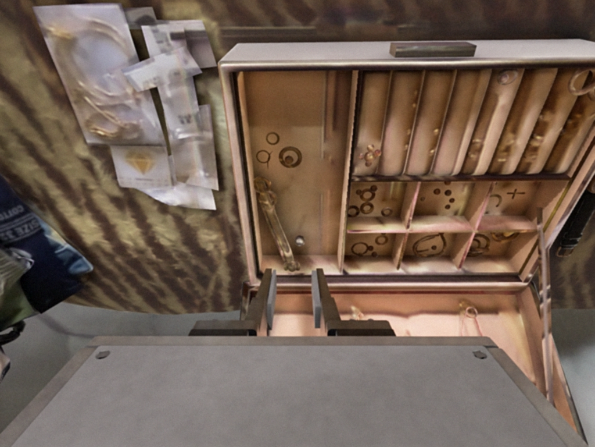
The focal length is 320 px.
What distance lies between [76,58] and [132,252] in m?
0.164

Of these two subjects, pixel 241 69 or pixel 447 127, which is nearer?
pixel 241 69

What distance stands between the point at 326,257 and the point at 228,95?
0.453 feet

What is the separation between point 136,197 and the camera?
10.02 inches

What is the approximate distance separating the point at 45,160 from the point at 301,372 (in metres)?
0.245

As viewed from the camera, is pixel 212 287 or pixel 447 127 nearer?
pixel 447 127

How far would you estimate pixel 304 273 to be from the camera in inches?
9.19

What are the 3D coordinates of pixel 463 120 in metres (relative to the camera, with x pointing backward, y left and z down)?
(-0.168, -0.086, -0.053)

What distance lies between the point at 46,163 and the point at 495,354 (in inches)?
11.63

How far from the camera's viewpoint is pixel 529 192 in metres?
0.213

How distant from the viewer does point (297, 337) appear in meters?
0.121

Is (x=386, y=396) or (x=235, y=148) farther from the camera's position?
(x=235, y=148)

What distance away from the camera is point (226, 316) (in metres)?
0.516

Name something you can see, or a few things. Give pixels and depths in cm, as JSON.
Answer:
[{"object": "narrow white packet", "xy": [156, 70], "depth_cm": 19.0}, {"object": "clear packet", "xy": [192, 150], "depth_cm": 22.5}, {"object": "translucent packet", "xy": [185, 113], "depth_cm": 20.8}]

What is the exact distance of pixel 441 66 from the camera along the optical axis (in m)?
0.145

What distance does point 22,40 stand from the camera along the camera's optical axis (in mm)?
191

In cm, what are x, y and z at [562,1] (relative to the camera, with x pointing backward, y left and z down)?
(-17.5, -14.4, -12.0)

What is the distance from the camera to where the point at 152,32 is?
18.1 cm
